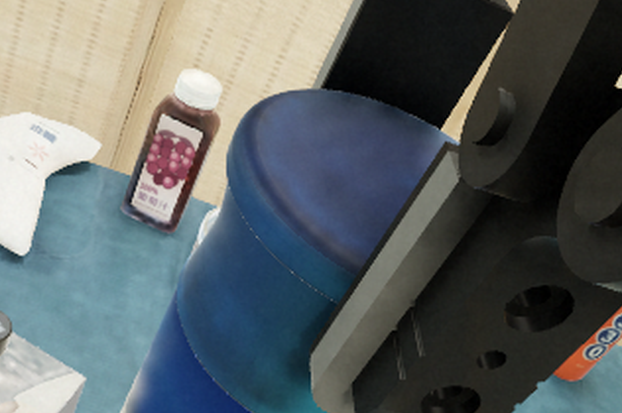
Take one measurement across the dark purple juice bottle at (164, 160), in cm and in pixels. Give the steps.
Real size ≈ 6.1 cm
Edges: (140, 150), (200, 175)
Apparent size = √((200 - 140)² + (175 - 150)²) = 65 px
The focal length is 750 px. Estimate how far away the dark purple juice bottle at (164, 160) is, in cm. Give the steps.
Distance from the camera = focal length · real size / apparent size = 750 · 6.1 / 65 = 70.4 cm
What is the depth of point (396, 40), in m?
0.12
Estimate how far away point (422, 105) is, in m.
0.12
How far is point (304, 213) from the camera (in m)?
0.09
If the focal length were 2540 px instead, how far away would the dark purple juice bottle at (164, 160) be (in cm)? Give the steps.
Distance from the camera = focal length · real size / apparent size = 2540 · 6.1 / 65 = 238.4 cm
